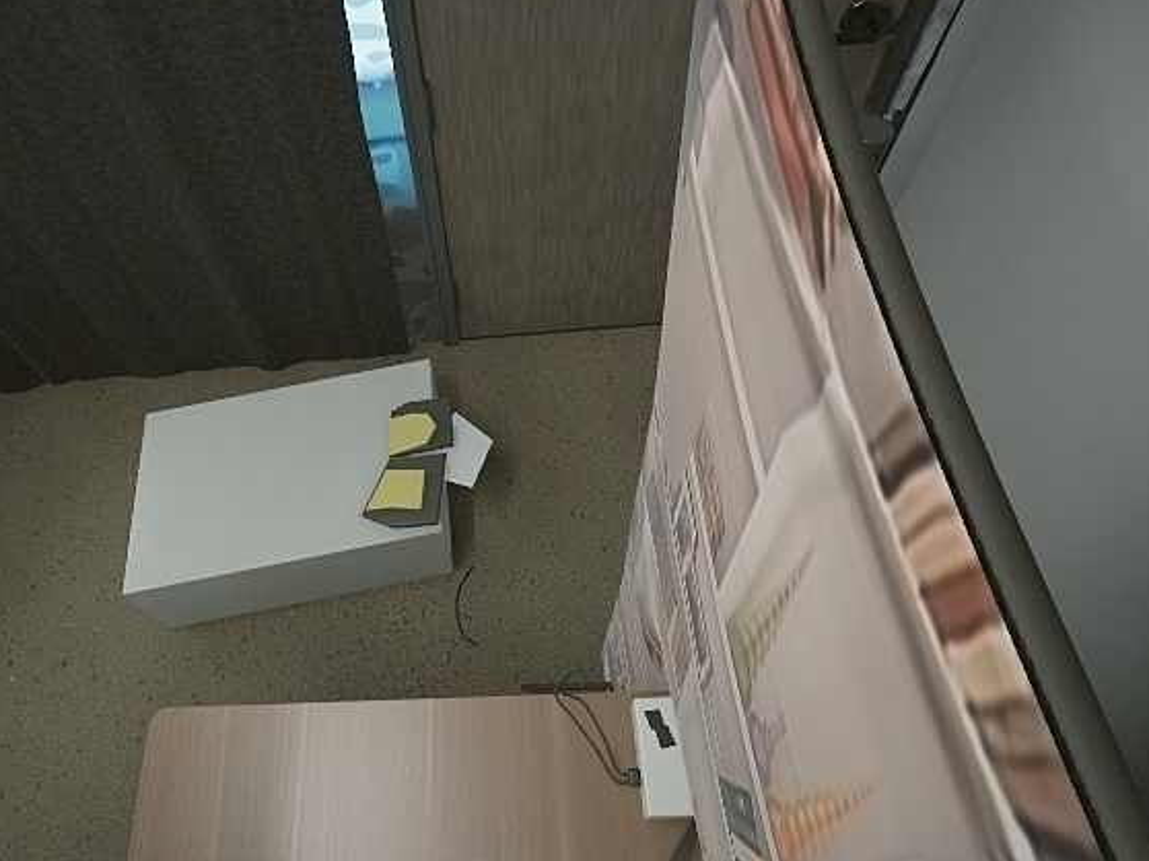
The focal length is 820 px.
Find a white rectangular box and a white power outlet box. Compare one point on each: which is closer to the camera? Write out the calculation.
White rectangular box: at (320, 522), depth ≈ 194.4 cm
White power outlet box: at (655, 777), depth ≈ 101.1 cm
Compare the depths: 101.1 < 194.4
Answer: white power outlet box
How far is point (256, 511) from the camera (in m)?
1.97
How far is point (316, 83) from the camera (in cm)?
164.5
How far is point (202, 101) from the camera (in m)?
1.68
